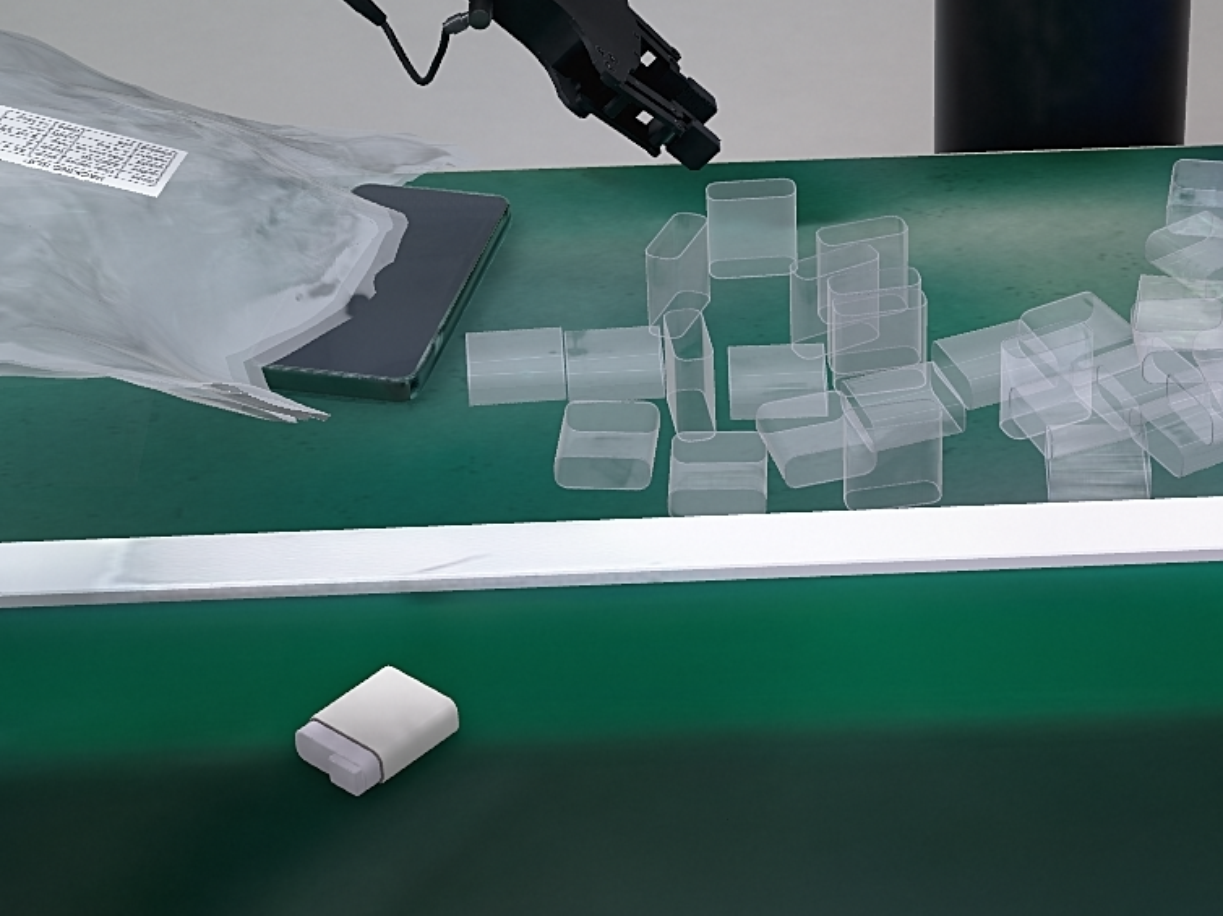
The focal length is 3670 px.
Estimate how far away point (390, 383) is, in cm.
160.8
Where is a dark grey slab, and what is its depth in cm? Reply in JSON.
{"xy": [446, 219], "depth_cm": 172.2}
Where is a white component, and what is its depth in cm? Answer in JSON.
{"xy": [417, 722], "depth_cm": 140.5}
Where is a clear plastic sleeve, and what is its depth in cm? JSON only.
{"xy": [910, 438], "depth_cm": 152.5}
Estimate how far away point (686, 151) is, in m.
1.613
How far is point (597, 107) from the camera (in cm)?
158.0
